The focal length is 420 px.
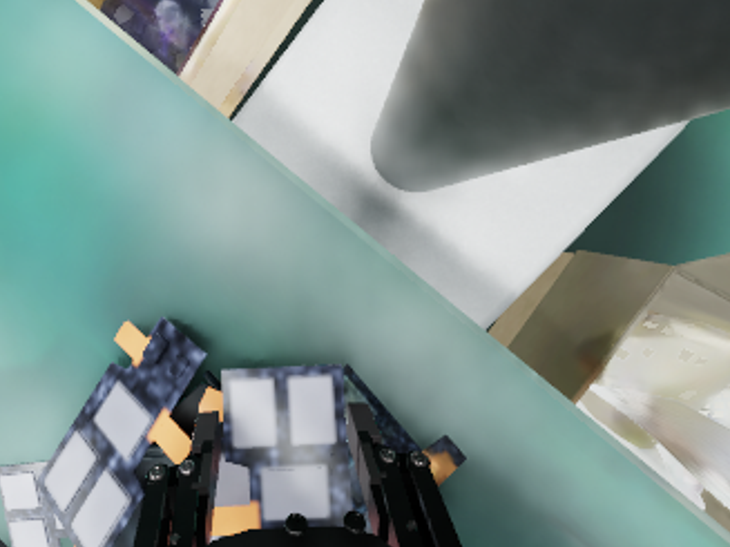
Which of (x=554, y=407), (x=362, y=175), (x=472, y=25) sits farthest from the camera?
(x=362, y=175)

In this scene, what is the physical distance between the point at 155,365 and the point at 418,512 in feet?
0.371

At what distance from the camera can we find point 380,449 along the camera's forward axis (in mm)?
154

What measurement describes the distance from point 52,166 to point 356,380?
17.2 cm

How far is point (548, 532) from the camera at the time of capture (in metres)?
0.203

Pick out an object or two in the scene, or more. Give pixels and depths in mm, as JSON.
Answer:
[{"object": "circuit board", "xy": [94, 447], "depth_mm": 165}]

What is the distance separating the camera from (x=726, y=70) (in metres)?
0.121

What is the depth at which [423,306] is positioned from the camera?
18.7 cm

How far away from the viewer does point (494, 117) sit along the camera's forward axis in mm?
205

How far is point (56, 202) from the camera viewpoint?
0.167 m

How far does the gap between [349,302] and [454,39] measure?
4.62 inches

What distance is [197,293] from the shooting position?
0.179 meters

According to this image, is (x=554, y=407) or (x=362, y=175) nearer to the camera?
(x=554, y=407)

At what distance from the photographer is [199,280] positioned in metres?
0.178

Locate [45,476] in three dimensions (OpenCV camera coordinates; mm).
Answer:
(-144, 91, 165)

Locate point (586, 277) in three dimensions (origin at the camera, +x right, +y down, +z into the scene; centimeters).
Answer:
(29.5, -0.2, 72.4)

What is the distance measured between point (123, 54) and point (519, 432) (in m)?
0.233

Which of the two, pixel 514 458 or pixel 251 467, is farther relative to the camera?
pixel 514 458
